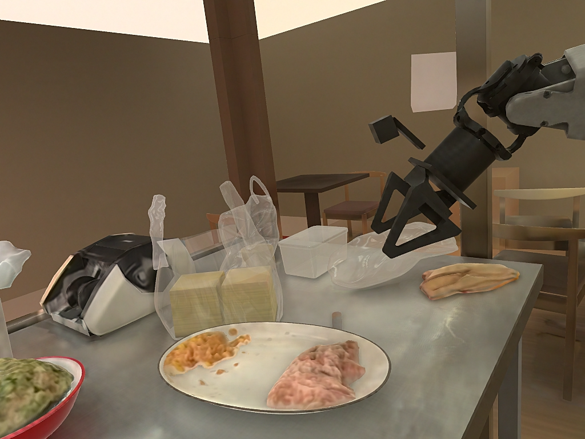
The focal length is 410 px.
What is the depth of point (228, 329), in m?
0.641
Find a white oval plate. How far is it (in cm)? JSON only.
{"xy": [217, 388], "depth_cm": 52.3}
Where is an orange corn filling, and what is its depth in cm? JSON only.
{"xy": [216, 342], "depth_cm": 61.3}
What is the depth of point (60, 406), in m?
0.446
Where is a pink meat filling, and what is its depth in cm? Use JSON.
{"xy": [325, 380], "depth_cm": 48.1}
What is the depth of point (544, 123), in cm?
41.4
